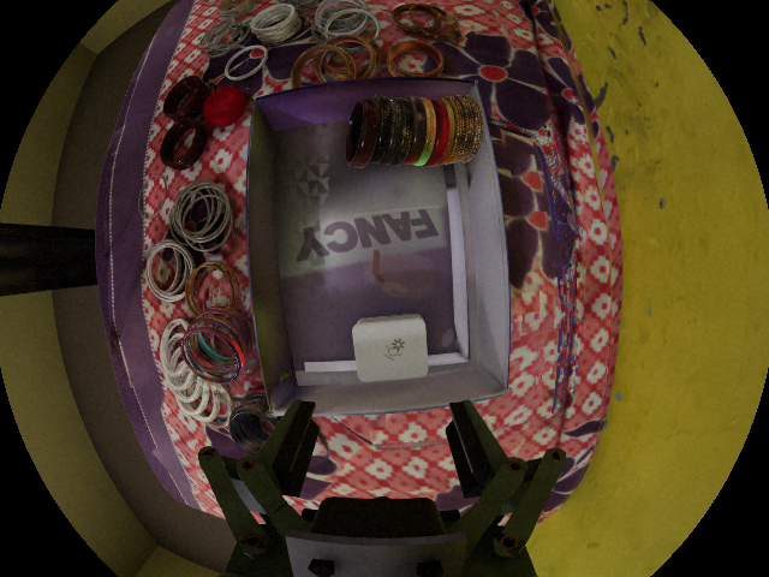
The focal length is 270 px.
**Say which of the dark red bangle at column 352, row 147 and the white flower print case at column 394, row 360 is closer to the gripper's fingertips.**
white flower print case

**Say the move that gets the fingers lined up with the red rounded ball at column 227, row 100. Give it in cm. Count right and up as positive.**
-17.0, +25.7

**What's the sideways correction so the jaws line up with the white bangle at column 166, row 334 (cm)? Positive means right.**
-27.1

**Which is closer to the gripper's jaws: the surface at column 675, row 243, or the surface at column 525, row 399?**
surface at column 525, row 399

**Do I correct left or right to get aligned with the single copper bangle at column 395, row 71?**
right

